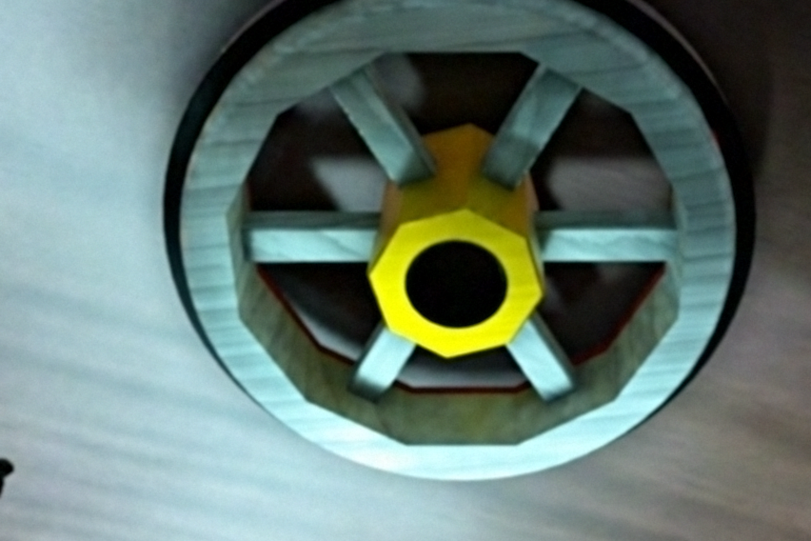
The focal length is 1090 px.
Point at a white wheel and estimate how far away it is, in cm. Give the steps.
Pixel: (447, 210)
Edge pixels: (186, 274), (729, 182)
Apparent size = sqrt((729 - 186)^2 + (274 - 182)^2) = 551 px
Real size ≈ 6.4 cm
Depth = focal length * real size / apparent size = 1090 * 6.4 / 551 = 12.7 cm
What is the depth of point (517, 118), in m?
0.125
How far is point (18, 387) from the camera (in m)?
0.162
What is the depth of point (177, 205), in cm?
13.0
